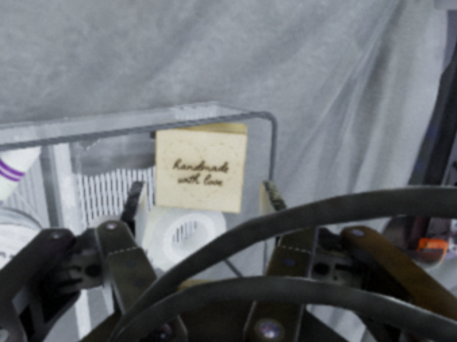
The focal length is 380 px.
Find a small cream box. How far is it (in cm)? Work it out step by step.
Position in the image: (203, 183)
Edges: (155, 162), (244, 168)
Size in pixels = √((244 − 155)² + (168 − 162)²) = 89 px
Actual size ≈ 5.1 cm
Depth = focal length × actual size ÷ size in pixels = 380 × 5.1 ÷ 89 = 21.8 cm
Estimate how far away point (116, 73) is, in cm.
21.4
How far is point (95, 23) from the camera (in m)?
0.206
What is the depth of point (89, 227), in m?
0.148
